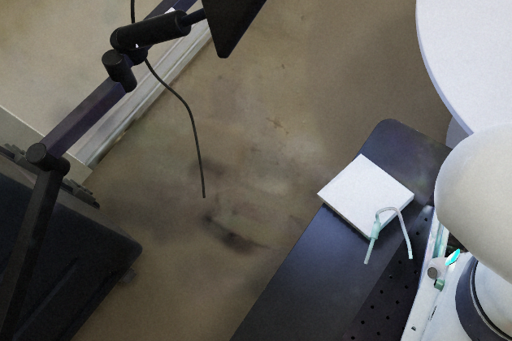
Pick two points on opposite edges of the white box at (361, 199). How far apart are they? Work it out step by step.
Physical size ~ 9.6 cm
Endpoints: (345, 219), (385, 172)
Apparent size = sqrt((385 - 345)**2 + (219 - 172)**2) = 62 px
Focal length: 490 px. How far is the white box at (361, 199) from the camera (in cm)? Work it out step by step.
Distance = focal length * physical size / apparent size = 490 * 9.6 / 62 = 75.9 cm
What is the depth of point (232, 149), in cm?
177.2
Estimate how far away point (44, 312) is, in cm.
132.3
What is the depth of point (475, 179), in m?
0.34
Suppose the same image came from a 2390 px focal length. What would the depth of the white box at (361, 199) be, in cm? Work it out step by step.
Distance = focal length * physical size / apparent size = 2390 * 9.6 / 62 = 370.1 cm
